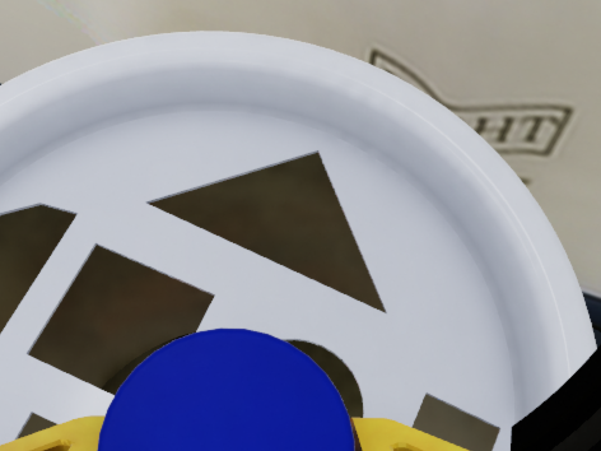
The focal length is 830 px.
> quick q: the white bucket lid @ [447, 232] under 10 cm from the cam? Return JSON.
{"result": false}
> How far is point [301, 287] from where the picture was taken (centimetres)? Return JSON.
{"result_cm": 20.7}
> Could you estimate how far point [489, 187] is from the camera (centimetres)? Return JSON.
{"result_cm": 20.2}
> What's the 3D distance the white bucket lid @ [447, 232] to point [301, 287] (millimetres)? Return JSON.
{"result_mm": 41}
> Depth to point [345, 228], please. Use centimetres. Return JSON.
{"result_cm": 29.0}
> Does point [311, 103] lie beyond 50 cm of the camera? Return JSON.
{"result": false}
